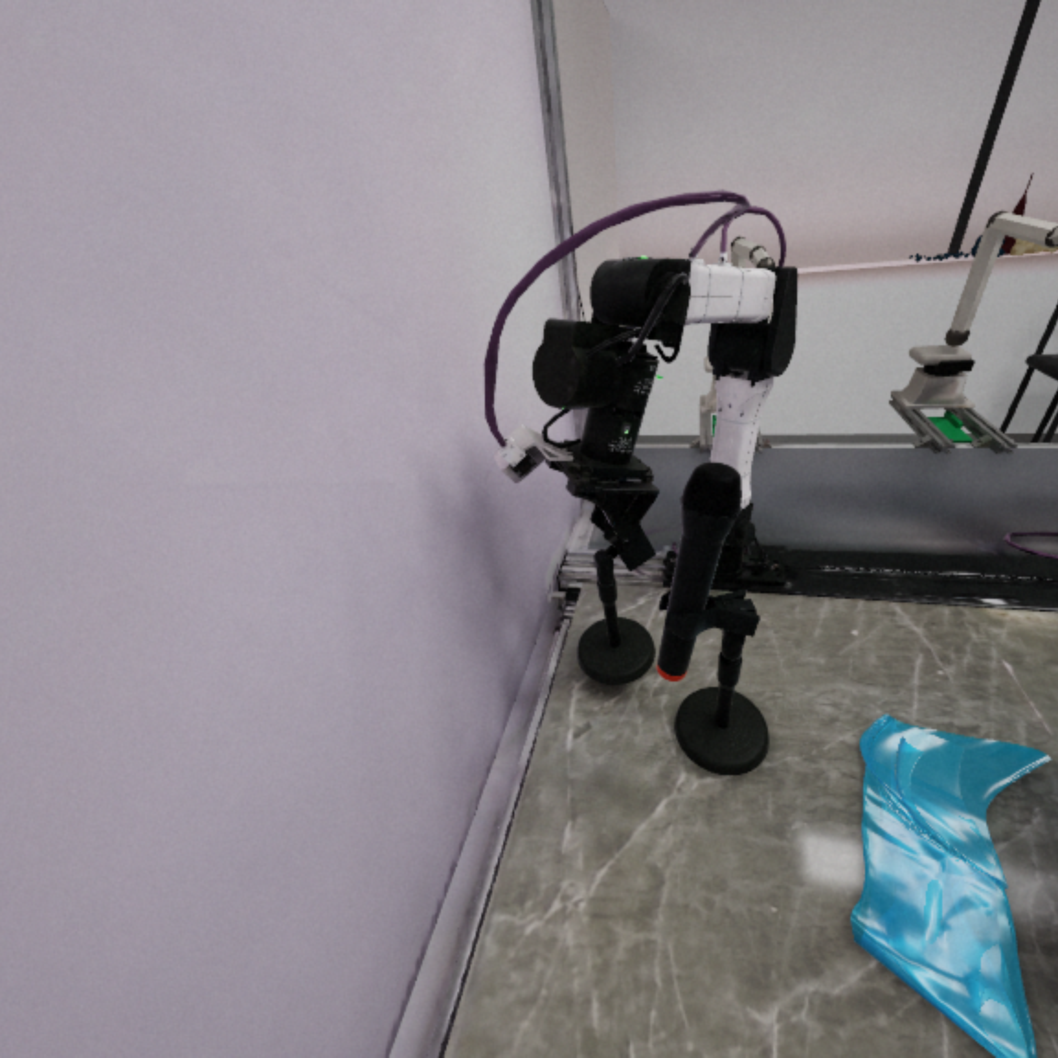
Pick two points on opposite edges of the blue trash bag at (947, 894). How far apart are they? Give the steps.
Physical size ~ 26.8 cm
Opposite edges: (942, 1013), (956, 735)
Apparent size = sqrt((956 - 942)**2 + (1013 - 735)**2) = 278 px
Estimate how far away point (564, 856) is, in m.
0.486
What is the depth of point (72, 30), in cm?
18.4
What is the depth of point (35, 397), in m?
0.178
